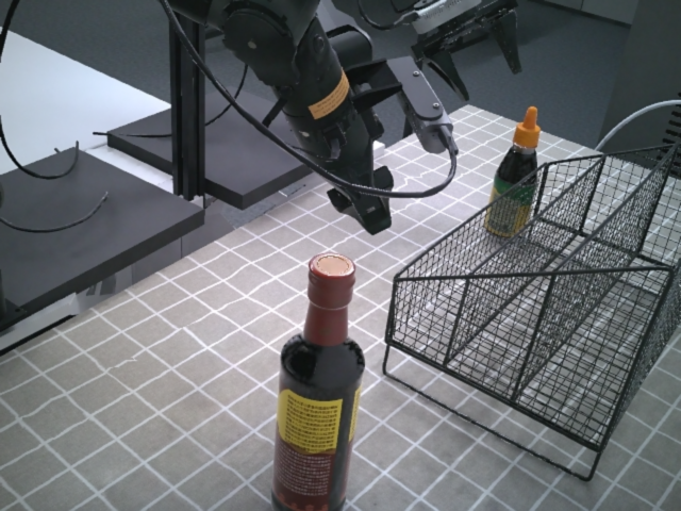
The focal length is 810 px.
[request] Which of the black wire rack @ column 637, row 374 and the dark seasoning bottle @ column 320, row 454 is at the front, depth-wise? Reply in plain English.
[reply] The dark seasoning bottle is in front.
[request] Which of point column 501, row 167 and point column 245, row 400 is at the front, depth-wise? Reply in plain English.
[reply] Point column 245, row 400 is in front.
[request] Which of point column 100, row 404 and point column 17, row 54 is at the front, depth-wise? Reply in plain English.
[reply] Point column 100, row 404 is in front.
[request] Which of point column 38, row 104 and point column 77, row 338 is at the front, depth-wise? Reply in plain English.
[reply] Point column 77, row 338 is in front.
[request] How far away from the viewer does point column 13, row 132 sit? Reply in plain English.
[reply] 116.8 centimetres or so.
